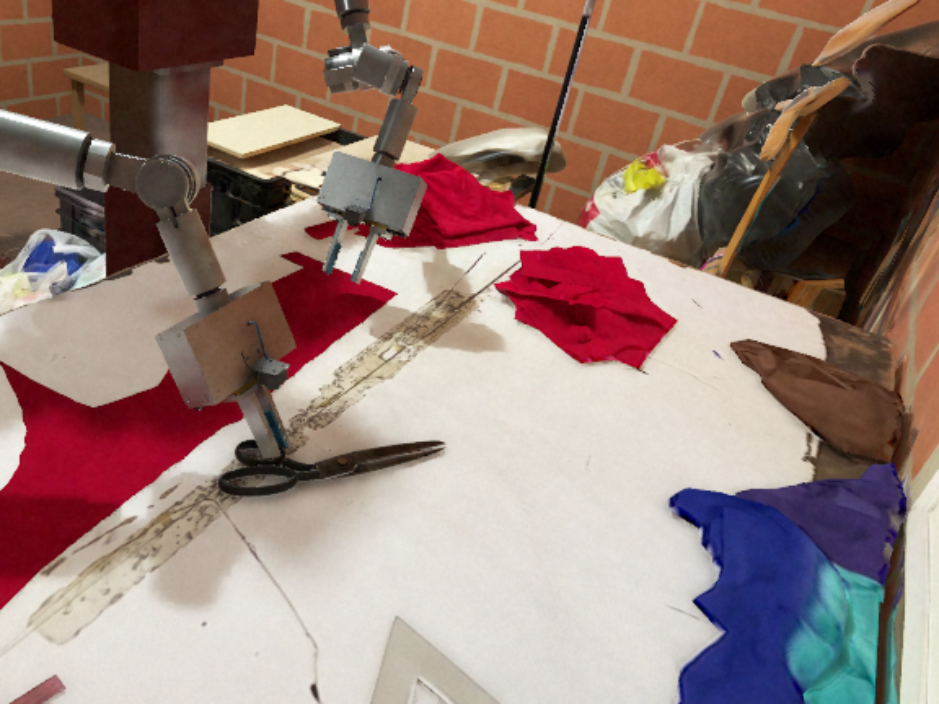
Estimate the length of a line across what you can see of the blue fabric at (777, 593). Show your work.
Real size ≈ 15.9 cm
Opposite edges: (696, 597), (845, 591)
Size in the image = sqrt((845 - 696)^2 + (597 - 591)^2) = 149 px
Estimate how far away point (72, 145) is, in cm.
79.0
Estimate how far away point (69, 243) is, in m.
2.393
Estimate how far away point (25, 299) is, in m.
2.230
